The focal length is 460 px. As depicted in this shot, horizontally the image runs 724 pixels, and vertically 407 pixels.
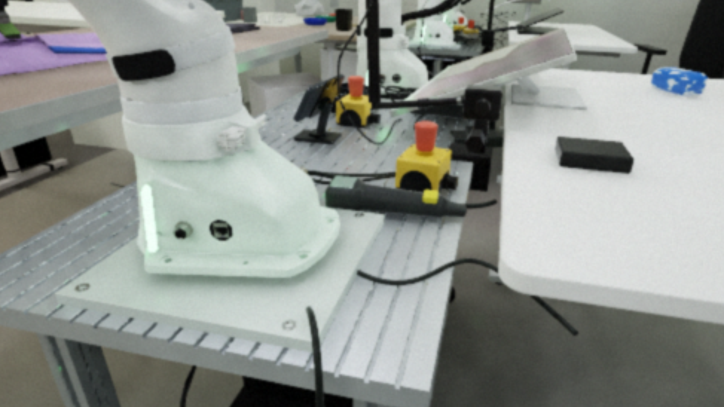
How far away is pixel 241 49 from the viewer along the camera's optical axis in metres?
1.007

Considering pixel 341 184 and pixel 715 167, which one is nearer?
pixel 341 184

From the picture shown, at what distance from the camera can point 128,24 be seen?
1.303 feet

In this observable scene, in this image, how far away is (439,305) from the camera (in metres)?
0.454

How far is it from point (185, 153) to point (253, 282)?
141mm

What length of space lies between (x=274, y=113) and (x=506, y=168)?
614 mm

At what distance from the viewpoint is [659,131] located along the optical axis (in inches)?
32.46

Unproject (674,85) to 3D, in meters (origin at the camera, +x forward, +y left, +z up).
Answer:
(1.088, -0.781, 0.296)

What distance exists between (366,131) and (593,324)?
1.052 meters

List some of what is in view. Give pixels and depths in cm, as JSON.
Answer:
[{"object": "emergency stop button", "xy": [427, 174], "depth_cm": 66.0}, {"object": "blue white packet", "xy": [695, 86], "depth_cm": 106.1}, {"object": "box", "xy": [611, 162], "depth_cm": 63.6}, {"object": "screen", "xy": [568, 100], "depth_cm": 100.7}, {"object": "phone stand", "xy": [324, 109], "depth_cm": 88.1}]

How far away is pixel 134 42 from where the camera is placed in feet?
1.330

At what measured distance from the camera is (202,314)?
1.407 feet

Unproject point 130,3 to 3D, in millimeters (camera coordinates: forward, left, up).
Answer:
(388, 189, 164)

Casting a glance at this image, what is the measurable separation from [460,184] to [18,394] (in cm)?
130.3

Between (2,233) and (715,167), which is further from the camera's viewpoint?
(2,233)

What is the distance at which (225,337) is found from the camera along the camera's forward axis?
420mm

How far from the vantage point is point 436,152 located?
69.4cm

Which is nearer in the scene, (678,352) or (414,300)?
(414,300)
